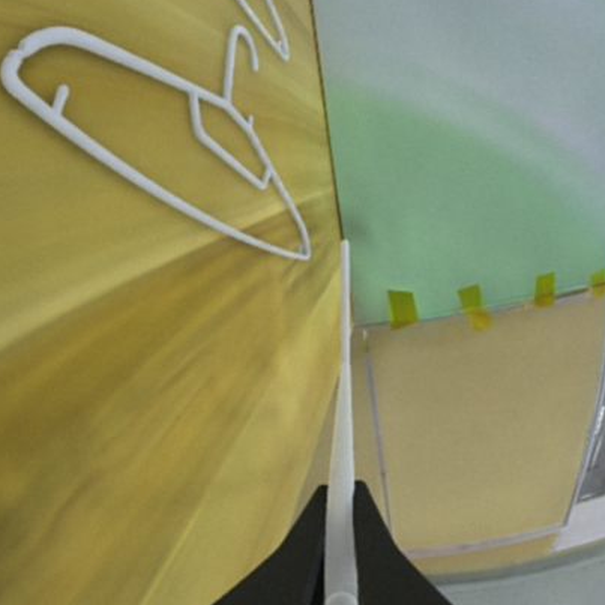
The white plastic clothes hanger @ column 66, row 36 and point column 568, row 89 differ in depth, and the closer of them is the white plastic clothes hanger @ column 66, row 36.
The camera depth at point column 490, row 219 is 64.0 centimetres.
Seen from the camera, point column 562, row 143 lies at a depth of 55.6 centimetres.
Point column 436, row 264 lies at roughly 68.8 centimetres from the camera.
